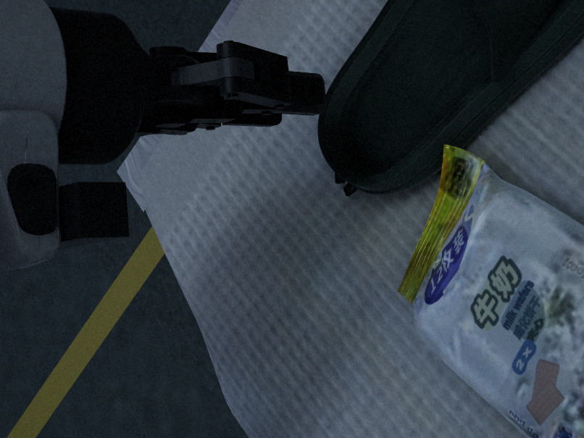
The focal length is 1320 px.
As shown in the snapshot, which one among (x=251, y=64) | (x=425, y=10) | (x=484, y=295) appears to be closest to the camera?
(x=251, y=64)

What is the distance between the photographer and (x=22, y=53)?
1.878 feet

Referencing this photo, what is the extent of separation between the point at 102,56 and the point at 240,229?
11.15 inches

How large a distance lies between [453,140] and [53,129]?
25.3 centimetres

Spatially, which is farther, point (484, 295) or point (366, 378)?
point (366, 378)

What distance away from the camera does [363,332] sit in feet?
2.58

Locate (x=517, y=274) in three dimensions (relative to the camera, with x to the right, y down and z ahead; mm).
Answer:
(113, 28, 663)

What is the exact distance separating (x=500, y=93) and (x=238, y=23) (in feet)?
0.80

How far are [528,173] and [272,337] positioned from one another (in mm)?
208

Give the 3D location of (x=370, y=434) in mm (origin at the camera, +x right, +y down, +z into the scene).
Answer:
(46, 126, 773)

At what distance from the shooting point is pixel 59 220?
59.0 cm

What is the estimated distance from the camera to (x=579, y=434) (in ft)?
2.06

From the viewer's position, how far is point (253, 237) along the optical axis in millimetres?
863

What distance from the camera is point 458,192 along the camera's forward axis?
727 mm

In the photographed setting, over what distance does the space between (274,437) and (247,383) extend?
0.04 meters

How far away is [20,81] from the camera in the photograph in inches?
22.47

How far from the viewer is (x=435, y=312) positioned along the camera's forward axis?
69.8cm

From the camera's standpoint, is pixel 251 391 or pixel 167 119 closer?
pixel 167 119

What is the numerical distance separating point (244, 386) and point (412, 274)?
167 millimetres

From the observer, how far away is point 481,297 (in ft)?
2.22

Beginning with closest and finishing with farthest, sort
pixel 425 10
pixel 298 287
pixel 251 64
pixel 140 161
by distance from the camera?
1. pixel 251 64
2. pixel 425 10
3. pixel 298 287
4. pixel 140 161

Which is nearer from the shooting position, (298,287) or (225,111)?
(225,111)

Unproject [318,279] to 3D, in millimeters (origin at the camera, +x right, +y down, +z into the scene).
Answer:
(16, 38, 819)
